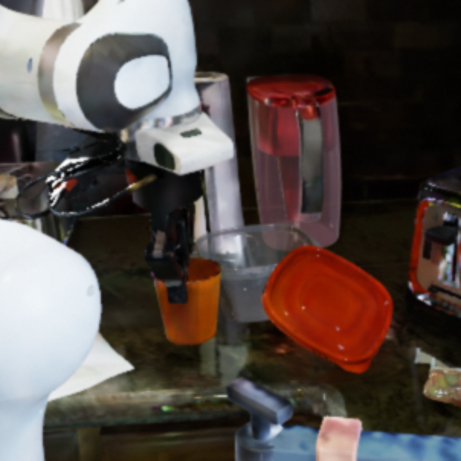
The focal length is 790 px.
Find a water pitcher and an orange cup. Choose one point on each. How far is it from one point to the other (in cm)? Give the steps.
Water pitcher: pixel (280, 138), depth ≈ 119.6 cm
Orange cup: pixel (203, 283), depth ≈ 89.3 cm
Gap across the image ≈ 19.9 cm
Depth gap = 119.6 − 89.3 = 30.3 cm
Total distance = √(gap across the image² + depth gap²) = √(19.9² + 30.3²) = 36.3 cm
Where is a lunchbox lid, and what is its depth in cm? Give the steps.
Pixel: (357, 322)
Opposite edges: (272, 273), (384, 337)
Apparent span = √((384 − 272)² + (337 − 273)²) = 129 px
True span ≈ 15.7 cm
Depth = focal length × true span / apparent span = 790 × 15.7 / 129 = 96.1 cm
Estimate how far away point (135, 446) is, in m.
0.91
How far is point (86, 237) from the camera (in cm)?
138.0
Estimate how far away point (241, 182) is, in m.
1.47
